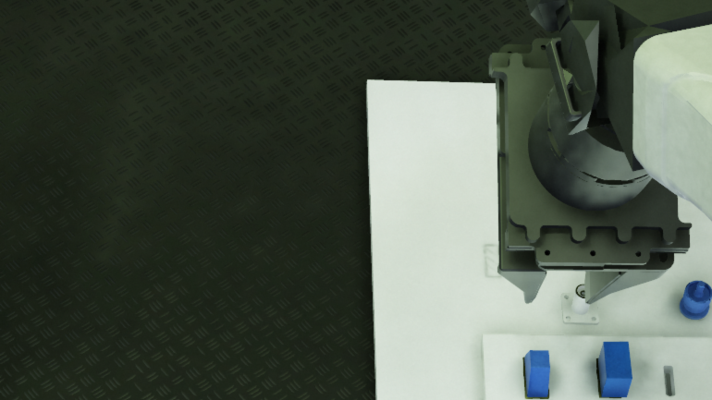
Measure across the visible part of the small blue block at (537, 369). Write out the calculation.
Real size ≈ 2.3 cm
Opposite edges: (537, 350), (537, 397)
Size in pixels = 397 - 350 = 47 px
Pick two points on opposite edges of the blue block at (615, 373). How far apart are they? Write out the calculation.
Real size ≈ 2.6 cm
Opposite edges: (615, 342), (615, 397)
Size in pixels = 397 - 342 = 55 px
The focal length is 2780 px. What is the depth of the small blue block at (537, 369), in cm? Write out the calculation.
Depth = focal length · real size / size in pixels = 2780 · 2.3 / 47 = 136.0 cm
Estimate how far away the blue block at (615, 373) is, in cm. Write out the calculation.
Depth = focal length · real size / size in pixels = 2780 · 2.6 / 55 = 131.4 cm
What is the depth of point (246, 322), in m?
1.351
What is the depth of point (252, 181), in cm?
140.0
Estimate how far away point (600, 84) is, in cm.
105.6
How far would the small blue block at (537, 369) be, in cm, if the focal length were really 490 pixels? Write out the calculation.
Depth = focal length · real size / size in pixels = 490 · 2.3 / 47 = 24.0 cm
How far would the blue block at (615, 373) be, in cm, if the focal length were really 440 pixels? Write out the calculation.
Depth = focal length · real size / size in pixels = 440 · 2.6 / 55 = 20.8 cm
